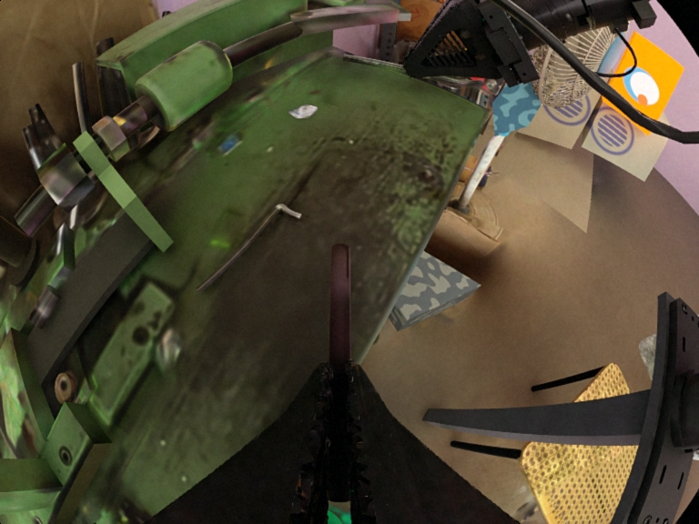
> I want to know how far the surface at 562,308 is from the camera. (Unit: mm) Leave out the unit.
965
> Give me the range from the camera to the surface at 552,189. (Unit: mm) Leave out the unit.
1245
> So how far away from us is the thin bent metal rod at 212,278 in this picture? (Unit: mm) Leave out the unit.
154
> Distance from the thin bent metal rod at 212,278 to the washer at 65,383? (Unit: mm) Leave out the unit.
122
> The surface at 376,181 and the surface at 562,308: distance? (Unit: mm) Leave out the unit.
1150
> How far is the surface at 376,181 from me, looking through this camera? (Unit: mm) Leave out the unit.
196
